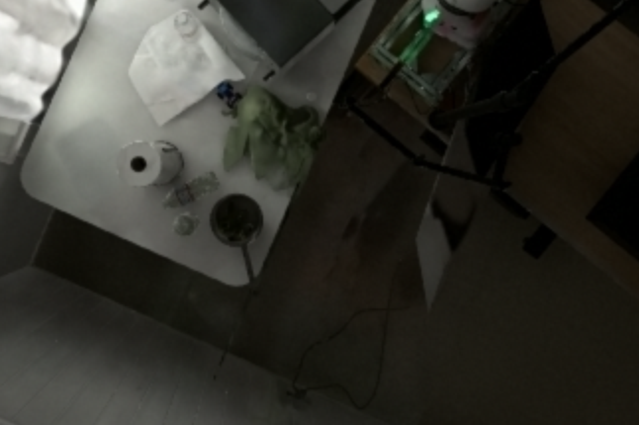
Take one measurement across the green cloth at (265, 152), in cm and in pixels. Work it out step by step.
Physical size ≈ 27.0 cm
Endpoints: (227, 134), (308, 173)
Apparent size = √((308 − 227)² + (173 − 134)²) = 90 px
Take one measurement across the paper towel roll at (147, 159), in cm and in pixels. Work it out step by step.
Physical size ≈ 11.0 cm
Endpoints: (147, 142), (147, 185)
Apparent size = 185 − 142 = 43 px
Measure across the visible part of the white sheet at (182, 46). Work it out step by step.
Physical size ≈ 27.4 cm
Endpoints: (168, 17), (206, 94)
Apparent size = √((206 − 168)² + (94 − 17)²) = 86 px
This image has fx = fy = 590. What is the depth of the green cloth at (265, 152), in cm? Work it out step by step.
Distance = focal length × physical size / apparent size = 590 × 27.0 / 90 = 177.0 cm
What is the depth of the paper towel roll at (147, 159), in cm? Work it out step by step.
Distance = focal length × physical size / apparent size = 590 × 11.0 / 43 = 150.9 cm
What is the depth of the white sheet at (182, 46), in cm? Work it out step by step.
Distance = focal length × physical size / apparent size = 590 × 27.4 / 86 = 188.0 cm
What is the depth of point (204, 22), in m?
1.810
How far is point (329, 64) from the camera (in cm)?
179.0
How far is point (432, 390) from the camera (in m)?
2.446
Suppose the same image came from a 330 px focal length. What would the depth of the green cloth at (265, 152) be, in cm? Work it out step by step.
Distance = focal length × physical size / apparent size = 330 × 27.0 / 90 = 99.0 cm
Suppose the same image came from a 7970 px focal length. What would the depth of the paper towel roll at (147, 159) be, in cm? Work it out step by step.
Distance = focal length × physical size / apparent size = 7970 × 11.0 / 43 = 2038.8 cm
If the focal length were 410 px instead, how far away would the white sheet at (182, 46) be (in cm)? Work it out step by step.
Distance = focal length × physical size / apparent size = 410 × 27.4 / 86 = 130.6 cm
